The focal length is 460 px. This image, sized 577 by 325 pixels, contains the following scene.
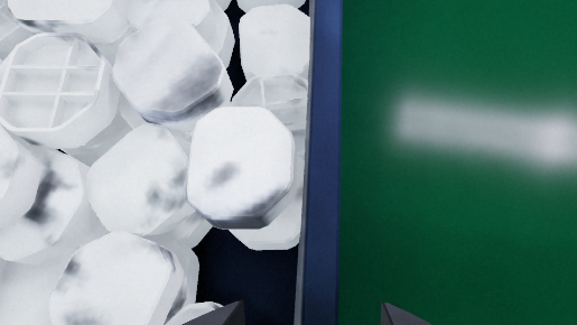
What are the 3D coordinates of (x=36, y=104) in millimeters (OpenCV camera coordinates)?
(-100, -23, 195)

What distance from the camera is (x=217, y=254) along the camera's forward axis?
212 mm

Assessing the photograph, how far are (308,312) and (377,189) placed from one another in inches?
4.10

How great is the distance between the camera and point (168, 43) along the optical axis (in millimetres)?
194

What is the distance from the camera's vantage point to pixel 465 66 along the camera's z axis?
247 millimetres

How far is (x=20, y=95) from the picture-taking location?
192 millimetres

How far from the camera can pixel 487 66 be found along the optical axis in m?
0.245

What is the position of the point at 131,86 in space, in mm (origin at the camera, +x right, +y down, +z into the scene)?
(-60, -30, 188)

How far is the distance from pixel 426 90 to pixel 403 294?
0.358 ft

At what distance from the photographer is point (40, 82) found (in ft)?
0.653

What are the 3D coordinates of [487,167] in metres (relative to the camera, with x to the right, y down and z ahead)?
(0.104, 0.003, 0.226)

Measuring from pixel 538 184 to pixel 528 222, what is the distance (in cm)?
2.1

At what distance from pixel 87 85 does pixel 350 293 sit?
145 millimetres

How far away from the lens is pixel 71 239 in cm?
19.5

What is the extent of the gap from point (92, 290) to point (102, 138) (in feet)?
0.240

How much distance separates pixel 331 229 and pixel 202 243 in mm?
89

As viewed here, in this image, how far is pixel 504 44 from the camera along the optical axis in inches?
9.81

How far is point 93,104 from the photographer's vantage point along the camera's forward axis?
187mm
